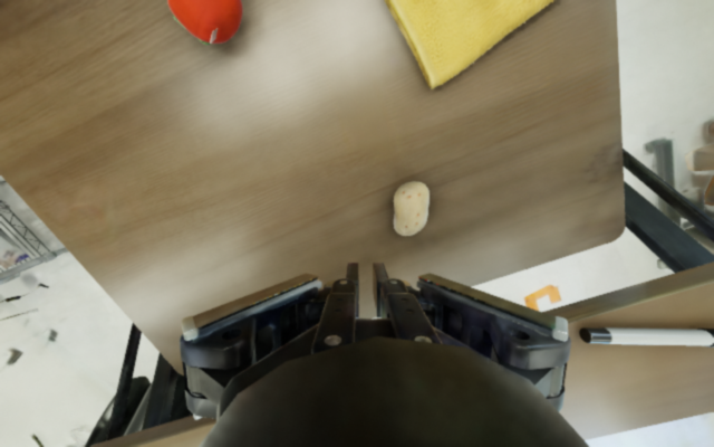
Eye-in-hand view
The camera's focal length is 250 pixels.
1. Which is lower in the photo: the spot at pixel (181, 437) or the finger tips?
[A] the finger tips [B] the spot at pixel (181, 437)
[B] the spot at pixel (181, 437)
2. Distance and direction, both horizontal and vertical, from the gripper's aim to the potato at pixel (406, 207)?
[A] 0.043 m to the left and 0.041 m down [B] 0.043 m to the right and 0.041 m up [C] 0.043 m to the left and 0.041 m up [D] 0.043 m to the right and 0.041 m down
[B] 0.043 m to the right and 0.041 m up
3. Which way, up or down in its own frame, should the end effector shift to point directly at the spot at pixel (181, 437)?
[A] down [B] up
[A] down
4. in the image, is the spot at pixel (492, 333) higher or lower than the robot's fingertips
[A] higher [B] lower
[B] lower
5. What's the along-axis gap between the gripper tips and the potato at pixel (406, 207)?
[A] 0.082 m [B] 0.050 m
[A] 0.082 m
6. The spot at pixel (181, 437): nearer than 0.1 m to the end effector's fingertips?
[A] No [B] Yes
[A] No
